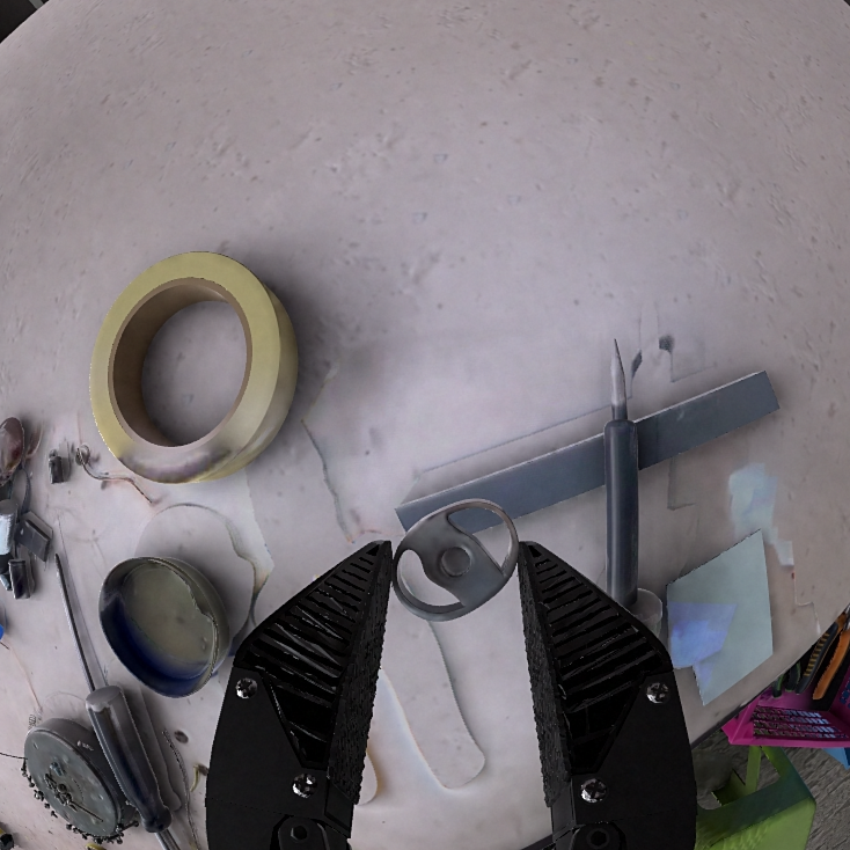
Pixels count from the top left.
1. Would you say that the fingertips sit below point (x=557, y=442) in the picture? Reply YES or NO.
YES
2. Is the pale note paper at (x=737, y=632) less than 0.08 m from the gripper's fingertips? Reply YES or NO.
NO
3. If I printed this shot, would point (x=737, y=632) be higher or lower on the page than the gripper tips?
Lower
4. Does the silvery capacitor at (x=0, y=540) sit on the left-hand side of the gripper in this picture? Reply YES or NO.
YES
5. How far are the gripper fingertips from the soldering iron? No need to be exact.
About 0.07 m
